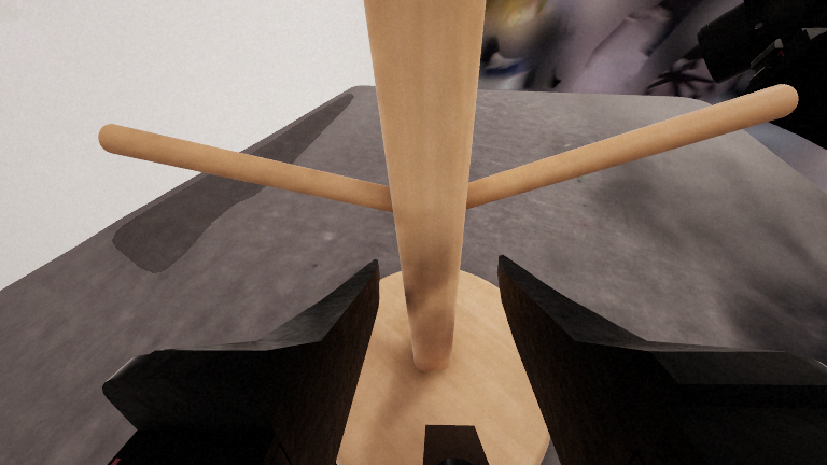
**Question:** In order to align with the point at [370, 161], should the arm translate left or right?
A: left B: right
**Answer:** A: left

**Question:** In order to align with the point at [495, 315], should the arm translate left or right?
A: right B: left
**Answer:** A: right

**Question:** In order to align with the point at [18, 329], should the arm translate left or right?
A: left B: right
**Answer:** A: left

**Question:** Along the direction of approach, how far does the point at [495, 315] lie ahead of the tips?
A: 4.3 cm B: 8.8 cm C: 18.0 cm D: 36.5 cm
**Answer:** A: 4.3 cm

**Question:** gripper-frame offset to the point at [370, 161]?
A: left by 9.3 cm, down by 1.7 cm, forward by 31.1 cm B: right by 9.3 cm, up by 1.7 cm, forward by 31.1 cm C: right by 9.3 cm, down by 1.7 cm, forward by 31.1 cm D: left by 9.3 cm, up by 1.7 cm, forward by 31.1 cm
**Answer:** A: left by 9.3 cm, down by 1.7 cm, forward by 31.1 cm

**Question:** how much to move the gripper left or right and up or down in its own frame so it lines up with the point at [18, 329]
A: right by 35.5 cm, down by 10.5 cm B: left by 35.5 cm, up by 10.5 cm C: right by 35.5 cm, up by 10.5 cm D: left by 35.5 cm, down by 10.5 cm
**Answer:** D: left by 35.5 cm, down by 10.5 cm

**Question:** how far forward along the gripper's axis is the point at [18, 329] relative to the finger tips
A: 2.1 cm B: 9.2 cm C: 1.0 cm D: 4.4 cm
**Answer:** D: 4.4 cm

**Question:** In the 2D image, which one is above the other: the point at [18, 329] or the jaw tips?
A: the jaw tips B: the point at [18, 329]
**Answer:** A: the jaw tips

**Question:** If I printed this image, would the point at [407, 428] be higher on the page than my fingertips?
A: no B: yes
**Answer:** A: no

